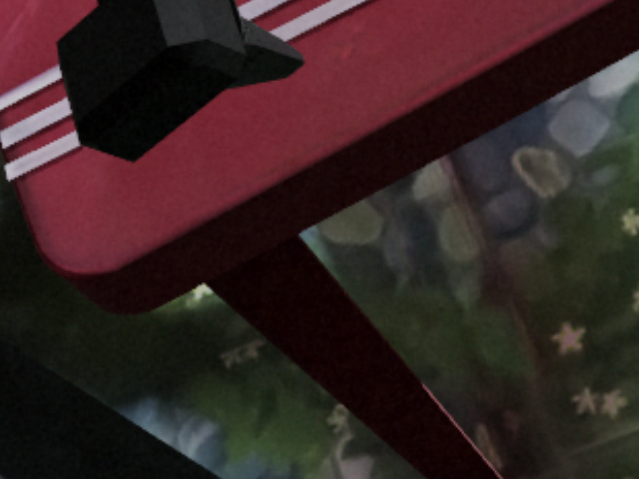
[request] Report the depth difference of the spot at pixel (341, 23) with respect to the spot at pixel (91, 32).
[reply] 27.7 cm
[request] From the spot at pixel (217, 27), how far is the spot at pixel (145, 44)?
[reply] 2.4 cm
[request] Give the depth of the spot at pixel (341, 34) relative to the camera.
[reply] 94.1 cm
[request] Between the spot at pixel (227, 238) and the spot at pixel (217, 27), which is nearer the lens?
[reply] the spot at pixel (217, 27)
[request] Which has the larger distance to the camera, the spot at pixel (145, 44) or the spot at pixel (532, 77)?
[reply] the spot at pixel (532, 77)
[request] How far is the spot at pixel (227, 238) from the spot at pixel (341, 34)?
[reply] 10.8 cm
